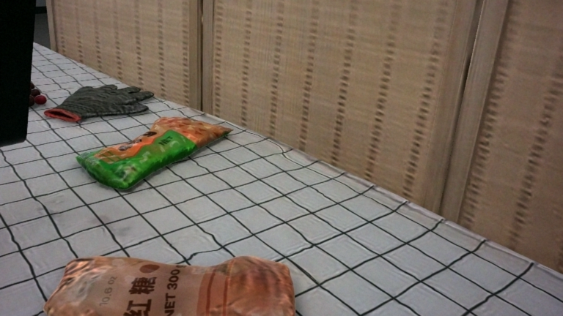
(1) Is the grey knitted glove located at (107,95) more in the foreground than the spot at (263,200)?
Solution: Nope.
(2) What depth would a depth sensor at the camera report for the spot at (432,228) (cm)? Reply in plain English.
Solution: From where the picture was taken, the spot at (432,228) is about 52.3 cm away.
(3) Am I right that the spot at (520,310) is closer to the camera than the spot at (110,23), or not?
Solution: Yep.
